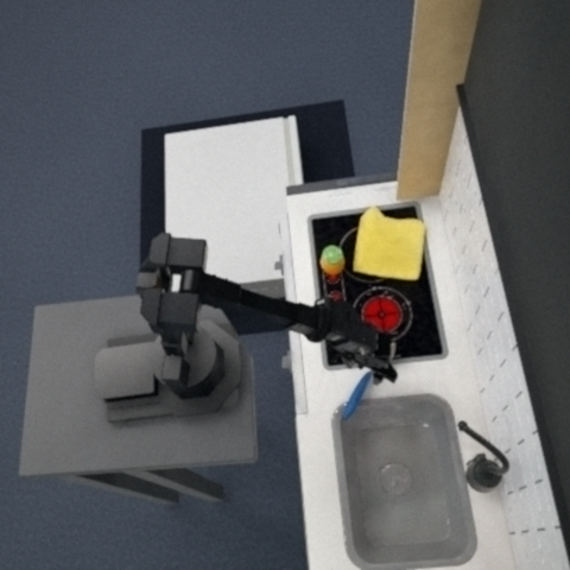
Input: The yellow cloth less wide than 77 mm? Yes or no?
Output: No
